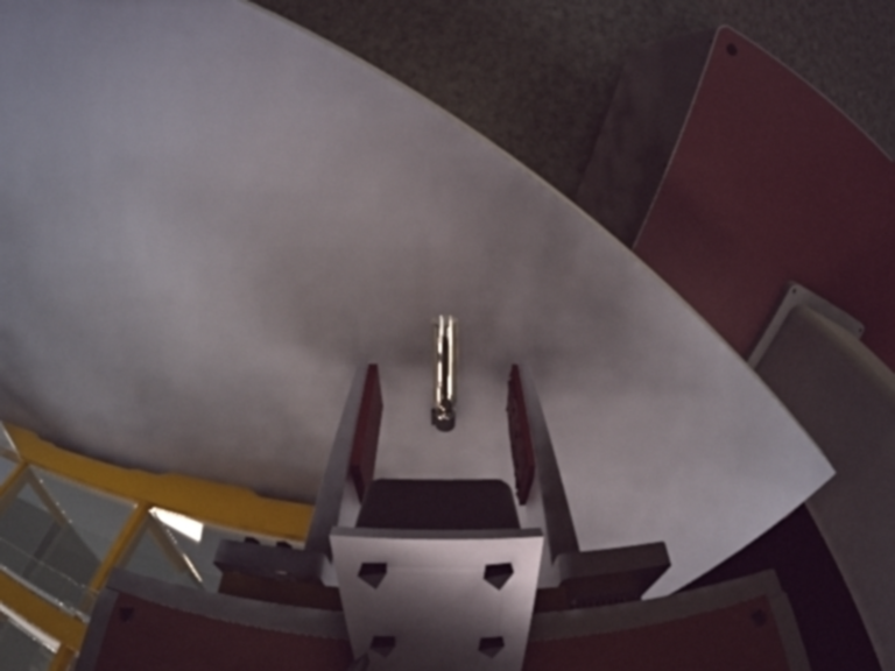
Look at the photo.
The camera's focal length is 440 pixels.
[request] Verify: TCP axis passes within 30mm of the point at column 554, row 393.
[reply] no
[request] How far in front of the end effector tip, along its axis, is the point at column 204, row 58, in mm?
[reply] ~29mm
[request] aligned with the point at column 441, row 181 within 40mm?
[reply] no
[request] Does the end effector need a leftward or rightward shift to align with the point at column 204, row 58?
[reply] left
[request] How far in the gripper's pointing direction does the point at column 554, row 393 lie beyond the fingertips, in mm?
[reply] ~8mm
